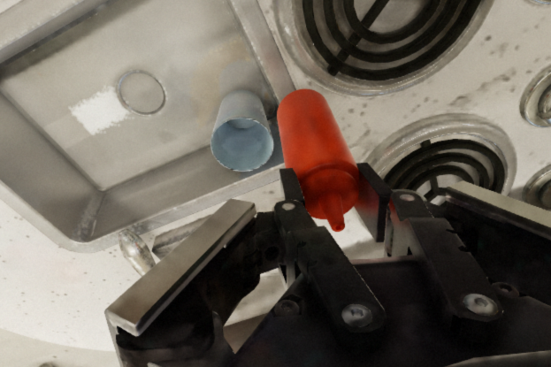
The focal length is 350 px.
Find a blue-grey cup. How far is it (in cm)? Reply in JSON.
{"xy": [253, 142], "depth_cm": 31.2}
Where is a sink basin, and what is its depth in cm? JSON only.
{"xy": [138, 50], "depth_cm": 28.8}
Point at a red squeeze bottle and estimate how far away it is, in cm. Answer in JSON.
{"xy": [299, 118], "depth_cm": 18.9}
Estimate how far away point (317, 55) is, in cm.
22.7
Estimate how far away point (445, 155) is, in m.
0.27
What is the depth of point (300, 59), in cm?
22.3
